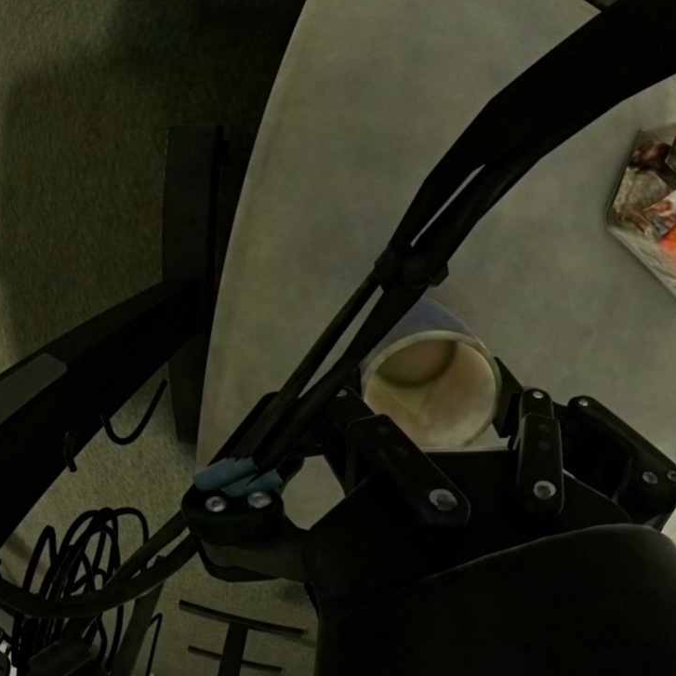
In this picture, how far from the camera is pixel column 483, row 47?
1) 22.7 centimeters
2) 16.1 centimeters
2

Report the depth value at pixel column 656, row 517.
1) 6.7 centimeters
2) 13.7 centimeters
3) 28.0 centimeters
1

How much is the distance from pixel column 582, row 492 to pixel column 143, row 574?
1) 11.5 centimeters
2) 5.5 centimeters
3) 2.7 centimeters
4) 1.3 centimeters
1

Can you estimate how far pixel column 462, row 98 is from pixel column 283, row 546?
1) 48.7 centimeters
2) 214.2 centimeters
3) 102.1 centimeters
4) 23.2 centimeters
4

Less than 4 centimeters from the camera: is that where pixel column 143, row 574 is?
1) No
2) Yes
1

